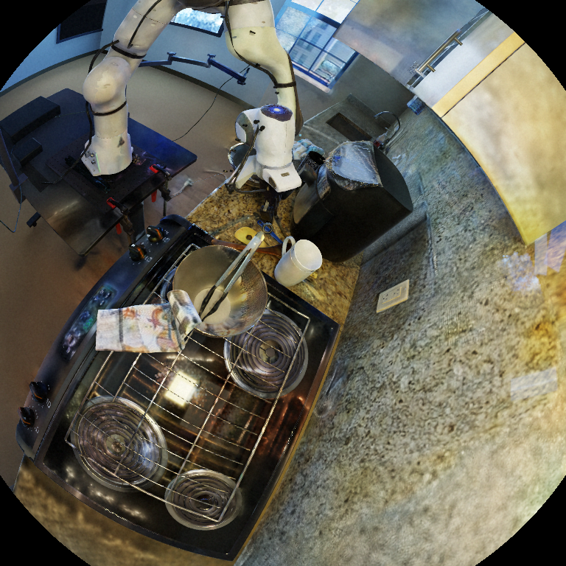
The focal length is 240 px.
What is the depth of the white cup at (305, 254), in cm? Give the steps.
Physical span ≈ 9.1 cm
Opposite edges: (295, 244), (318, 268)
Apparent span = √((318 − 295)² + (268 − 244)²) = 33 px
Distance from the camera = focal length × physical span ÷ apparent span = 240 × 9.1 ÷ 33 = 66.2 cm
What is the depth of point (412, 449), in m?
0.273
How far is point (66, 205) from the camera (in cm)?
50.8
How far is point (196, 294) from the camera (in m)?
0.543
